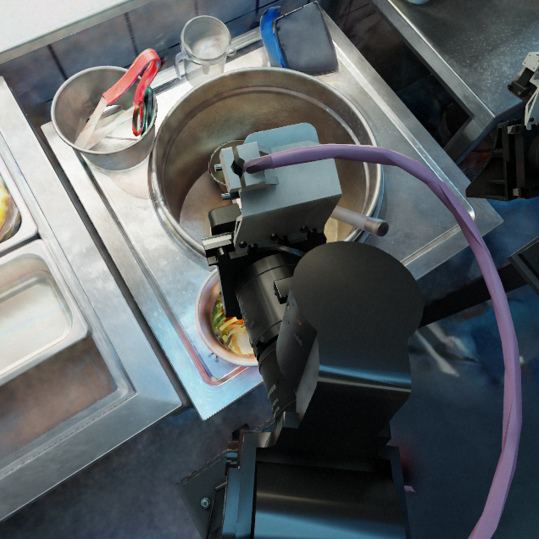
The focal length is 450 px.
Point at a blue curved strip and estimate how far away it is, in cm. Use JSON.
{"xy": [267, 38], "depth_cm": 91.5}
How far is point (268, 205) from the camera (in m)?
0.24
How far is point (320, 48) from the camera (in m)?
0.93
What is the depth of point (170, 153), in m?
0.89
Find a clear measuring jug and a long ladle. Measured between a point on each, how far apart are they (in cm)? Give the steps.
Clear measuring jug: pixel (198, 32), depth ≈ 83.8 cm
Long ladle: pixel (363, 221), depth ≈ 73.7 cm
Offset across the image ≈ 45.9 cm
Depth offset = 83.8 − 73.7 = 10.1 cm
Distance = √(offset across the image² + depth offset²) = √(45.9² + 10.1²) = 47.0 cm
